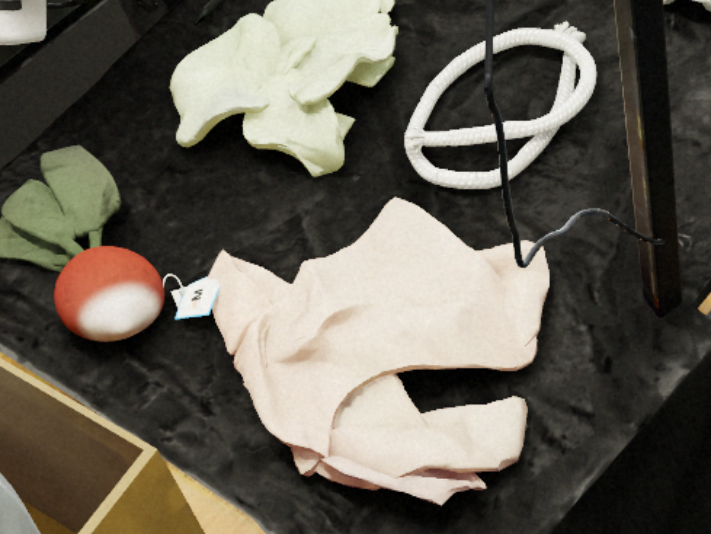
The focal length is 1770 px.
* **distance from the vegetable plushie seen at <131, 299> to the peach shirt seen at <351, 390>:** 0.20 m
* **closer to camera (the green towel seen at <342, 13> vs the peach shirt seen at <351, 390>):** the peach shirt
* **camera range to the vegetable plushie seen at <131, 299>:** 1.40 m
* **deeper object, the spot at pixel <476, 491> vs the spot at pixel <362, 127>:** the spot at pixel <362, 127>
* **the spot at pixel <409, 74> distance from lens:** 1.54 m
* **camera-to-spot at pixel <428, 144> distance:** 1.47 m
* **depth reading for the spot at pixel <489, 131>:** 1.46 m
